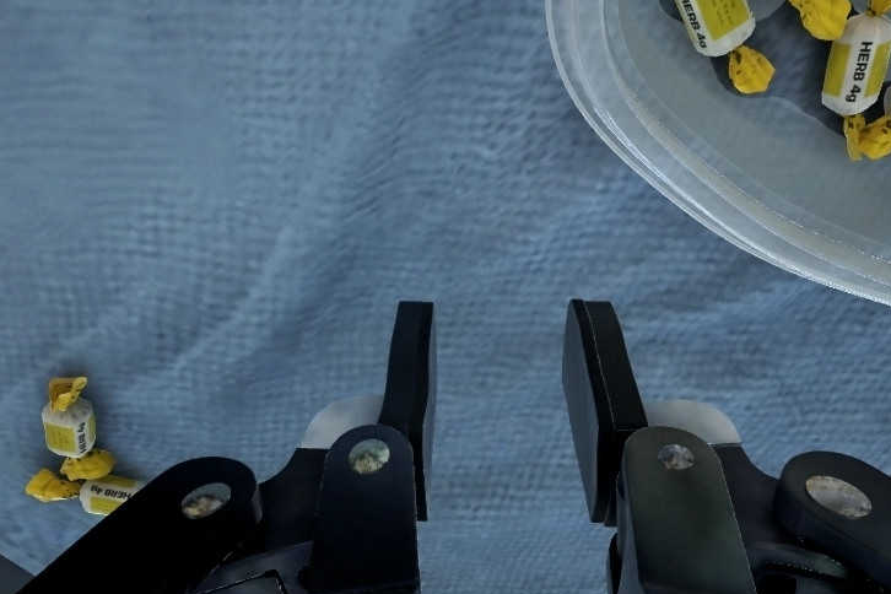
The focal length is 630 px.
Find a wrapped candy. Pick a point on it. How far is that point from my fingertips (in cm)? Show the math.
Where the fingertips would meet: at (503, 338), depth ≈ 12.8 cm
Wrapped candy: at (870, 49), depth ≈ 16.4 cm
Ahead = object depth − fingertip depth = 16.4 − 12.8 = 3.6 cm
Right of the fingertips ≈ 9.7 cm
Down from the fingertips ≈ -7.2 cm
Distance = √(ahead² + right² + down²) = √(3.6² + 9.7² + (-7.2)²) = 12.6 cm
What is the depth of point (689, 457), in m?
0.08
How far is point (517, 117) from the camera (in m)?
0.19
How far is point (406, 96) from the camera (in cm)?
18.5
